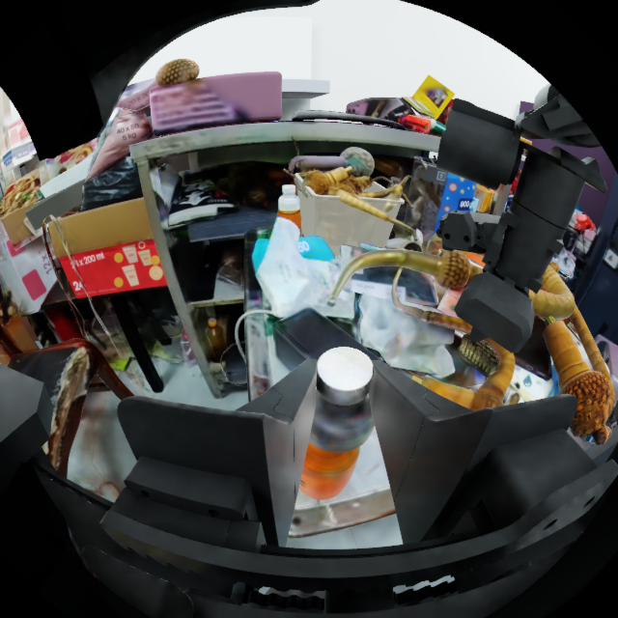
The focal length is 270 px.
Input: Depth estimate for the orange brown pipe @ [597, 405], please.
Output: about 15.5 cm
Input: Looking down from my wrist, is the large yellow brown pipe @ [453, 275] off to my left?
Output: nope
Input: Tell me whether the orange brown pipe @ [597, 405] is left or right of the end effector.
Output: right
